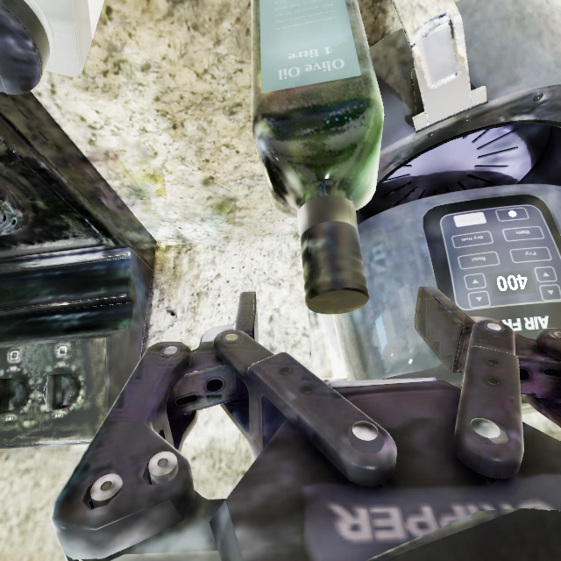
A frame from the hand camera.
The dark green oil bottle near (316, 140) — depth?
Answer:
7.2 in.
The surface at (90, 344) — depth?
Answer:
19.3 in.
The surface at (192, 195) — depth?
Answer:
21.7 in.
